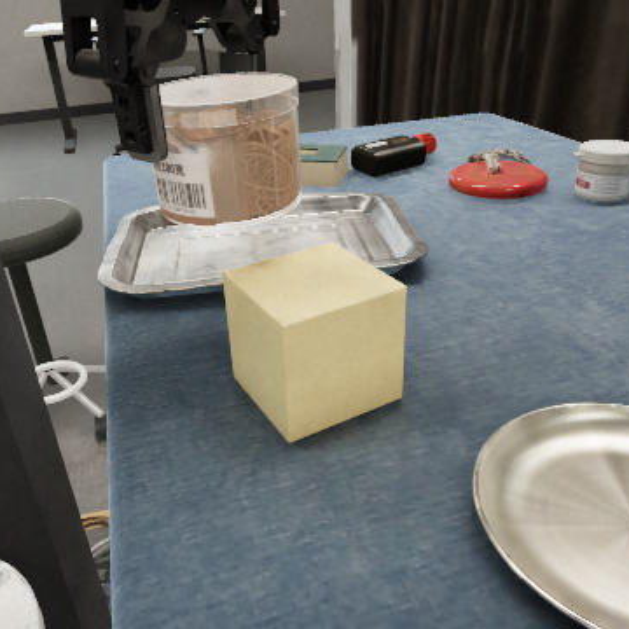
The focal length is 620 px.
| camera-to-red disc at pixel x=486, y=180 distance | 61.6 cm |
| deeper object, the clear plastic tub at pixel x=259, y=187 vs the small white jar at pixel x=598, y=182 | The small white jar |
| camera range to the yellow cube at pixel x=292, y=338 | 28.4 cm |
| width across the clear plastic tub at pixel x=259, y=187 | 5.1 cm |
